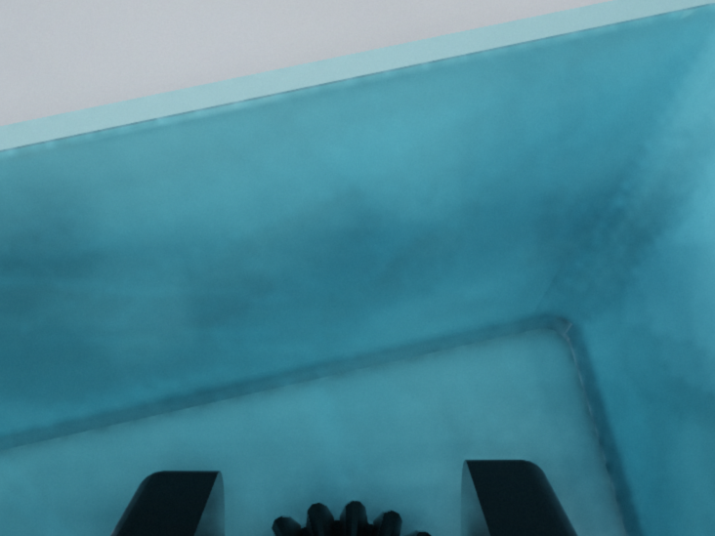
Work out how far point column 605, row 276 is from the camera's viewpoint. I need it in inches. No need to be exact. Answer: 5 in
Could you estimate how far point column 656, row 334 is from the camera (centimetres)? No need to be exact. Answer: 11 cm
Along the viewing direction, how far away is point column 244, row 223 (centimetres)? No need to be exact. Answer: 9 cm
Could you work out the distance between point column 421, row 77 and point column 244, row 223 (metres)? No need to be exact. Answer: 0.02 m
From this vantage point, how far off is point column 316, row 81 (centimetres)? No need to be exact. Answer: 7 cm
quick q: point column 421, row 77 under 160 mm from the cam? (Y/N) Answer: Y
